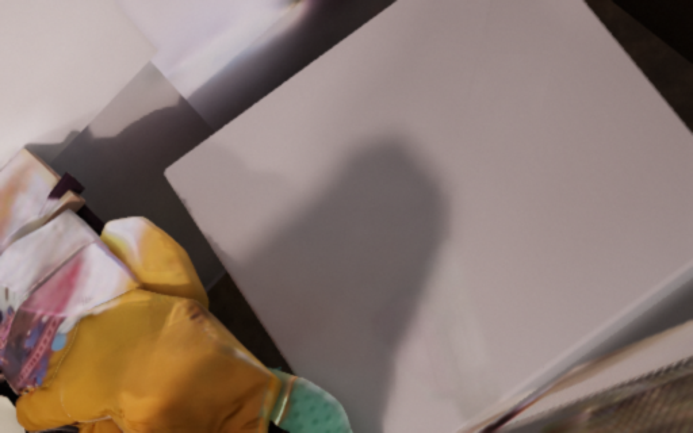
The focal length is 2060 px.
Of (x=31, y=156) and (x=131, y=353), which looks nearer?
(x=131, y=353)

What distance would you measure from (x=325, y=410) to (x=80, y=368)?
0.362 meters

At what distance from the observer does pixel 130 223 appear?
313.5 cm

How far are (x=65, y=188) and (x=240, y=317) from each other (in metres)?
0.830

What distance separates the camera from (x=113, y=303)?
3.027 metres

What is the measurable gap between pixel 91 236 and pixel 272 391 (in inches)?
15.44

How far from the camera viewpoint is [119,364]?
2.960 metres

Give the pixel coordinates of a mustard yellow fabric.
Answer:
(217, 387)

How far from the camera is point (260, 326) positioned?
3922mm

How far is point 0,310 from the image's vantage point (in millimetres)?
3135

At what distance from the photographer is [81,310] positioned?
9.936 feet

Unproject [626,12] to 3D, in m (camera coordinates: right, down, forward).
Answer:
(0.534, -0.389, 3.930)

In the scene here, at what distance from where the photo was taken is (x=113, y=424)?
3010 millimetres

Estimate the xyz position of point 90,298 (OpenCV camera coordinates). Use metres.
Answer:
(-0.380, 0.121, 3.045)

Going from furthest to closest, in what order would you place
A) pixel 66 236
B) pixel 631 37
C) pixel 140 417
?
pixel 631 37 → pixel 66 236 → pixel 140 417

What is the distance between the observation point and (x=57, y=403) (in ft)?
9.923

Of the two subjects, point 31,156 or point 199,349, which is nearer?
point 199,349

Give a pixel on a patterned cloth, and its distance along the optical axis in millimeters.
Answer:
[38, 328], 3038 millimeters

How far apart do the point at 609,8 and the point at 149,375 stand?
4.660ft
